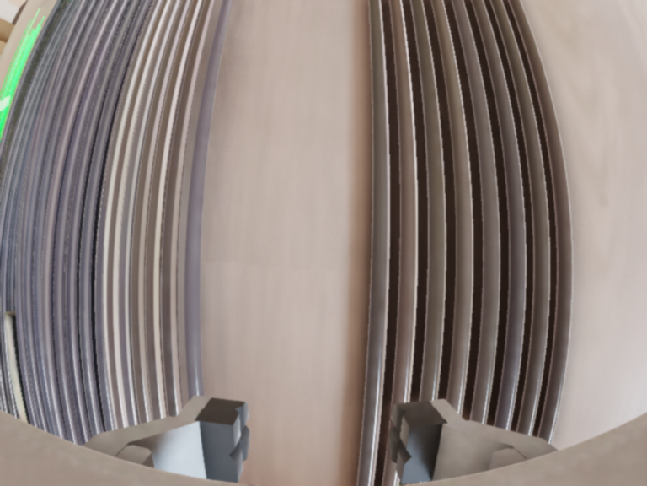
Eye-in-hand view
Seen from the camera, the thin rod at <153, 350> lies at a depth of 7 inches.
In terms of distance to the camera, between the surface at <520, 411> and the surface at <3, 299> the larger belongs to the surface at <3, 299>.
The depth of the surface at <353, 10> exceeds that of the surface at <464, 19> by 1 inch.
The estimated depth of the surface at <447, 148> from the camera is 7 inches.
Along the camera's viewing axis, the surface at <50, 386> is 8 inches out.
